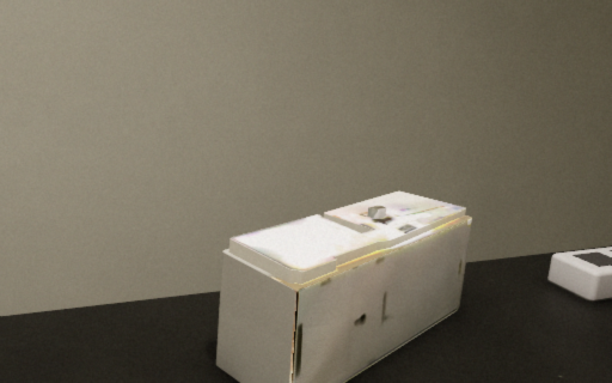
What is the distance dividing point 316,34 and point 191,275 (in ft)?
2.200

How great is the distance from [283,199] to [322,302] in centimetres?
130.6

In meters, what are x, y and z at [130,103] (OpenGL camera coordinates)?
(-0.387, 0.194, -1.449)

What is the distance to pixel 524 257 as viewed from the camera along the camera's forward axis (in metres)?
0.706

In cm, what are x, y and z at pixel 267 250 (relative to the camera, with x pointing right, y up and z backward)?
(-2.3, -3.6, -39.6)

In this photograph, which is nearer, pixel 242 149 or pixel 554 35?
pixel 242 149

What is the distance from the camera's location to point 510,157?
2022 millimetres

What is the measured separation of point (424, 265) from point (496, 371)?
89 mm

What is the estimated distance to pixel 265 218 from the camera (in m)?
1.681

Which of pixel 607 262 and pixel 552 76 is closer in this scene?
pixel 607 262

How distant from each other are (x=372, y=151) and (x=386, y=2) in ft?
1.271

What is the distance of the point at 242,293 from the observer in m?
0.401

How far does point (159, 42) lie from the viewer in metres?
1.444

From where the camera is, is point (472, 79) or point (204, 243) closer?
point (204, 243)

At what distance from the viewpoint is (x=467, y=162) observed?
1947 millimetres

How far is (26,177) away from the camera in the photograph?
1.390m

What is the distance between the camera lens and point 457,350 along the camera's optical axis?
19.07 inches
